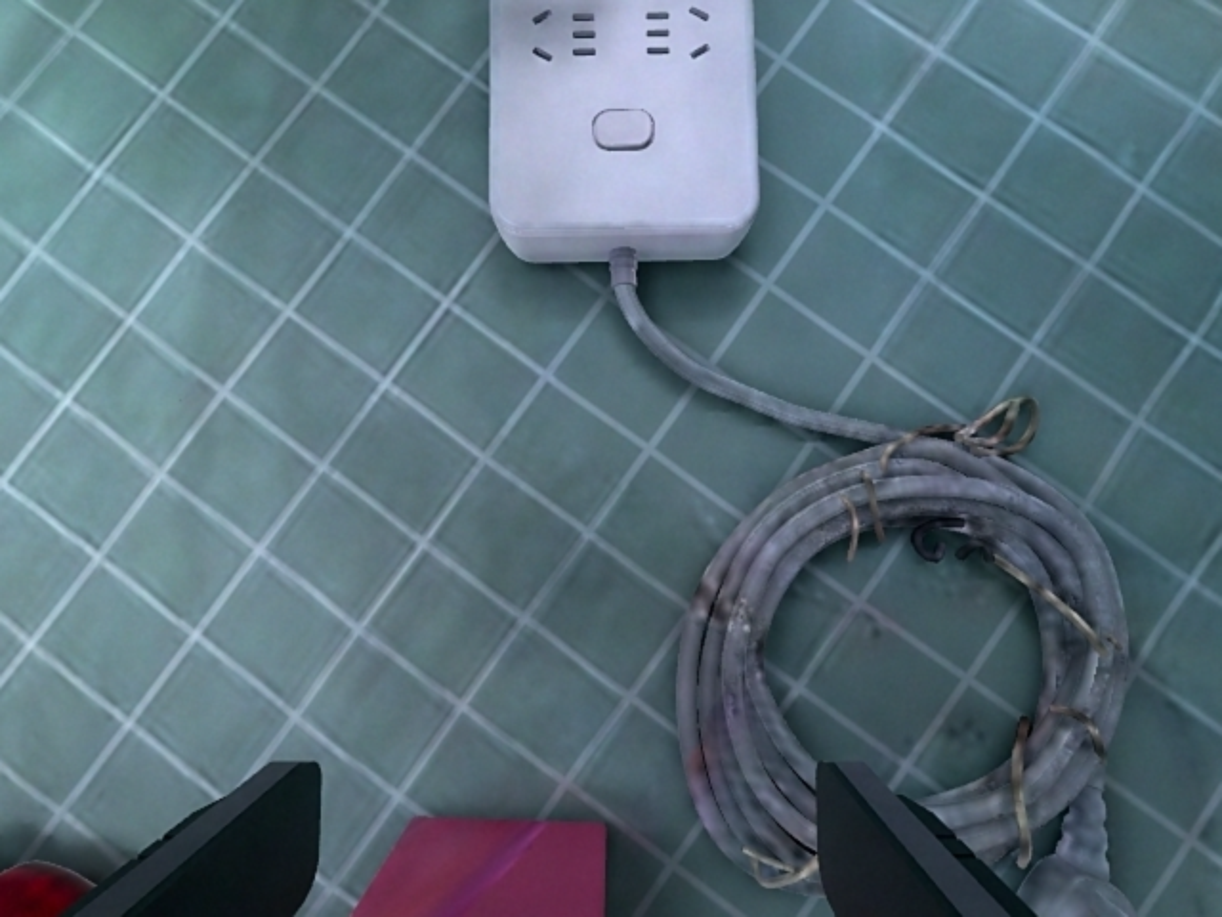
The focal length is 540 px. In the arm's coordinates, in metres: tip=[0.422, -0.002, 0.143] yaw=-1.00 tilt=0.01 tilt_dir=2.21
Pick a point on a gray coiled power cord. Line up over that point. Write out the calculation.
Gray coiled power cord: at (884, 474)
Where the gripper would land: (593, 642)
Error right in the picture ≈ 0.102 m
Error up in the picture ≈ 0.061 m
Picture right, in the arm's axes = (cos(yaw), sin(yaw)) = (cos(-1.00), sin(-1.00)) = (0.540, -0.841)
Picture up, in the arm's axes = (-sin(yaw), cos(yaw)) = (0.841, 0.540)
Move = error right × picture right + error up × picture up = 0.102 × (0.540, -0.841) + 0.061 × (0.841, 0.540) = (0.106, -0.053) m
Goal = tip + move = (0.422, -0.002) + (0.106, -0.053) = (0.528, -0.055) m
Length of the move = √(0.106² + (-0.053)²) = 0.119 m
Lined up to begin with (within 0.02 m)? 0.119 ≥ 0.02, so no
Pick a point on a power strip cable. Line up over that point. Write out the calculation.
Power strip cable: at (724, 390)
Where the gripper would land: (593, 642)
Error right in the picture ≈ 0.049 m
Error up in the picture ≈ 0.093 m
Picture right, in the arm's axes = (cos(yaw), sin(yaw)) = (cos(-1.00), sin(-1.00)) = (0.540, -0.841)
Picture up, in the arm's axes = (-sin(yaw), cos(yaw)) = (0.841, 0.540)
Move = error right × picture right + error up × picture up = 0.049 × (0.540, -0.841) + 0.093 × (0.841, 0.540) = (0.105, 0.009) m
Goal = tip + move = (0.422, -0.002) + (0.105, 0.009) = (0.527, 0.007) m
Length of the move = √(0.105² + 0.009²) = 0.105 m
Lined up to begin with (within 0.02 m)? 0.105 ≥ 0.02, so no
